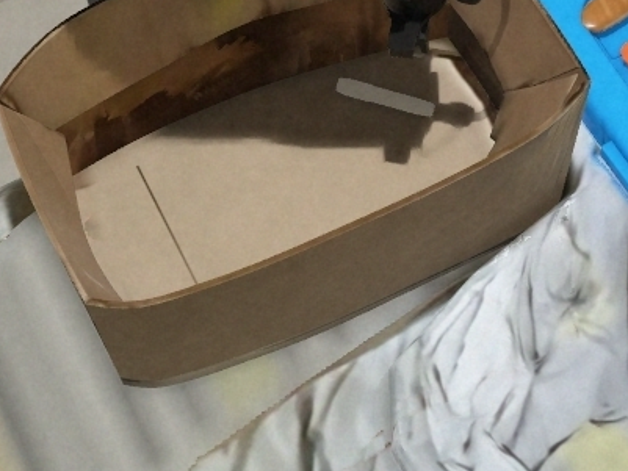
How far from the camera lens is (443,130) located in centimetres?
166.6

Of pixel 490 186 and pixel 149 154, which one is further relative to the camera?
pixel 149 154

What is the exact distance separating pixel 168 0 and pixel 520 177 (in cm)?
41.2

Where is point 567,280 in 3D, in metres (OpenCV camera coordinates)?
(0.281, 0.050, 1.570)

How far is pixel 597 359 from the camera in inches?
60.03

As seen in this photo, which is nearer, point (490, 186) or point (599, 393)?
point (490, 186)

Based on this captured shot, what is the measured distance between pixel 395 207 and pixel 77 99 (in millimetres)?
395

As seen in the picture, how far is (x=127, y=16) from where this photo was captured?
147.8 cm

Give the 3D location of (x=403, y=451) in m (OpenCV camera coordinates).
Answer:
(0.094, 0.227, 1.495)

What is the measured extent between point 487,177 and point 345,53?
0.38 meters

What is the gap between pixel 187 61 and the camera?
62.80 inches

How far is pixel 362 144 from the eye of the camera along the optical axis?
5.439 ft

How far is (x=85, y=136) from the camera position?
5.246 ft

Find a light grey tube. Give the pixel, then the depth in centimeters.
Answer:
[392, 97], 165.6 centimeters

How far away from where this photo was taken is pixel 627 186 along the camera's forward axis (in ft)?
4.96

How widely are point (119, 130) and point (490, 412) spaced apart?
527mm

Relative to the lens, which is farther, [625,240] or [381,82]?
[381,82]

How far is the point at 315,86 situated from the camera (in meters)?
1.69
